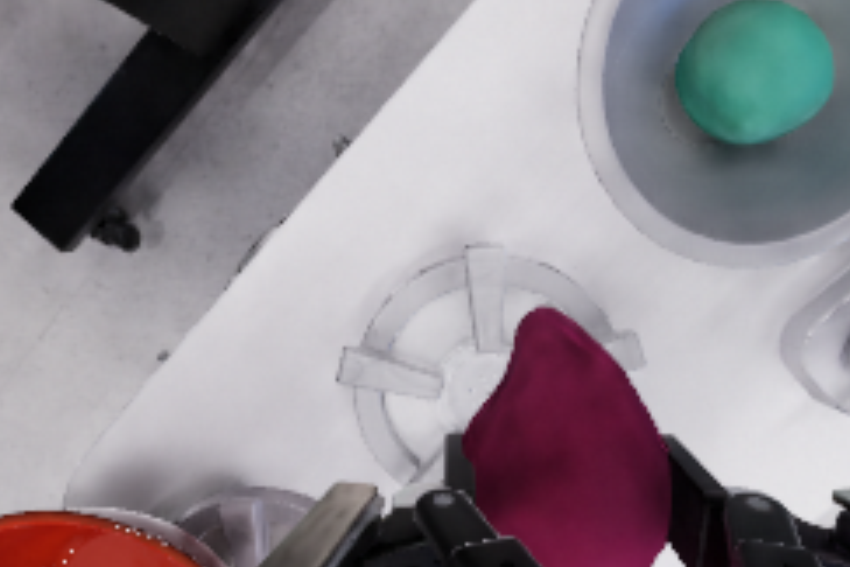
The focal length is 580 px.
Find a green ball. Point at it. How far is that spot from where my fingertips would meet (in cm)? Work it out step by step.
Where the fingertips would meet: at (556, 461), depth ≈ 16.9 cm
Green ball: at (750, 40), depth ≈ 24.4 cm
Forward = object depth - fingertip depth = 24.4 - 16.9 = 7.5 cm
Right of the fingertips ≈ 9.8 cm
Down from the fingertips ≈ -16.5 cm
Total distance = √(forward² + right² + down²) = √(7.5² + 9.8² + (-16.5)²) = 20.6 cm
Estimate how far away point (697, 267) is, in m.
0.270
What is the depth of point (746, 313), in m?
0.276
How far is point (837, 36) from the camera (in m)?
0.280
